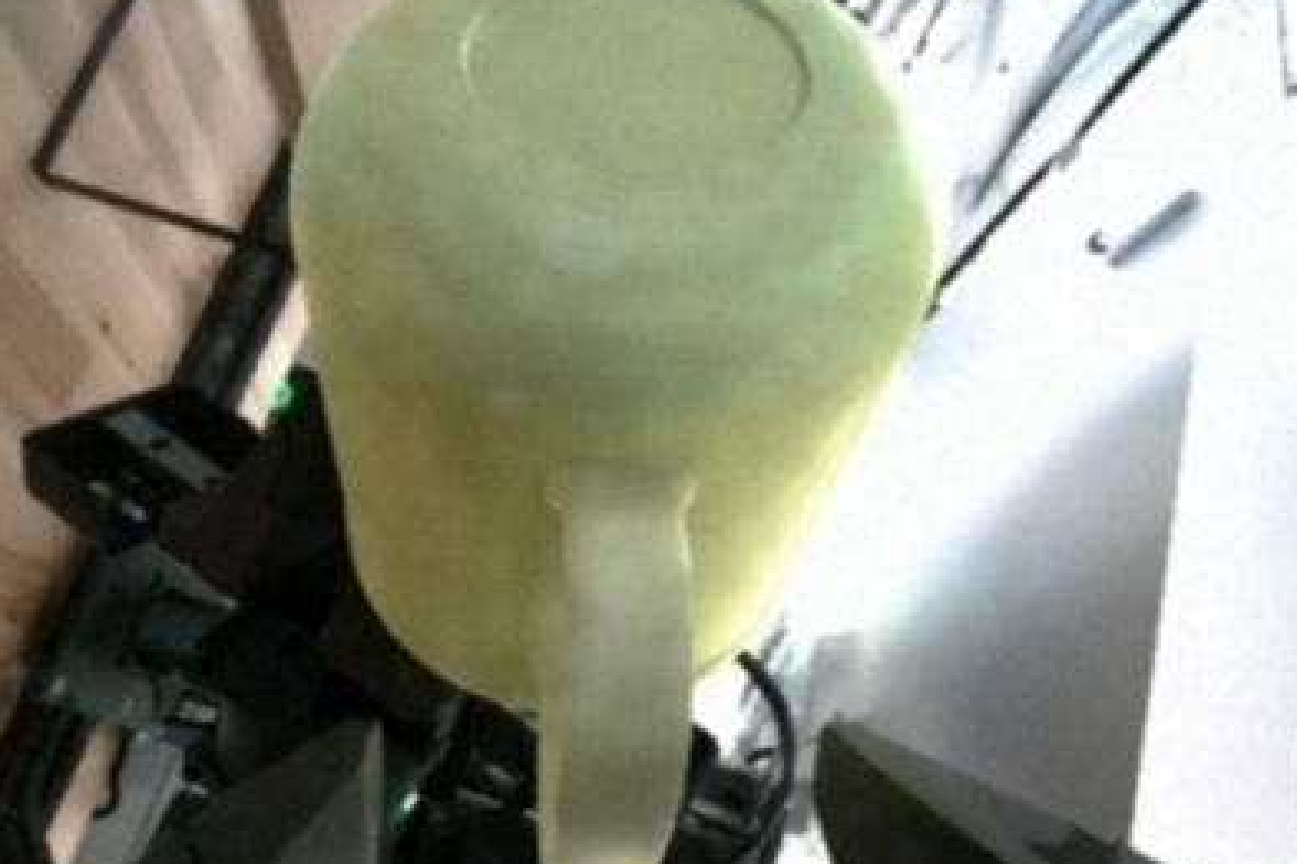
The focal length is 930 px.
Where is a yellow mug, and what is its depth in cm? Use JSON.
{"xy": [603, 422], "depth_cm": 9.4}
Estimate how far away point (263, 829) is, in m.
0.08
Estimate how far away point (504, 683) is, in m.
0.15
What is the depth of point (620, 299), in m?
0.09
